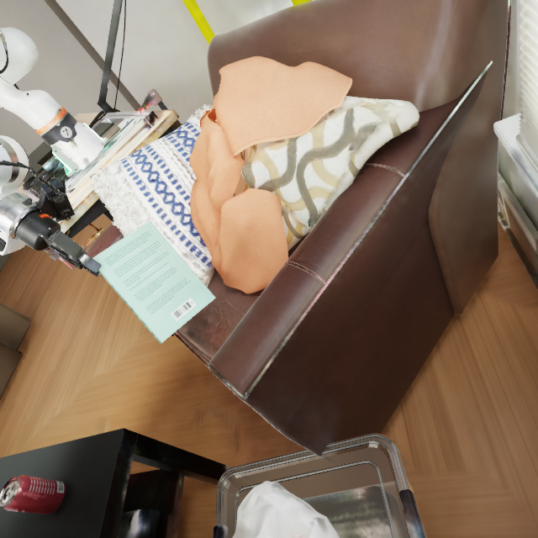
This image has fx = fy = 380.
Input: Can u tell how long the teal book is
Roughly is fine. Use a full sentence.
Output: The length of the teal book is about 24 centimetres.
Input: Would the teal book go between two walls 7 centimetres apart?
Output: No.
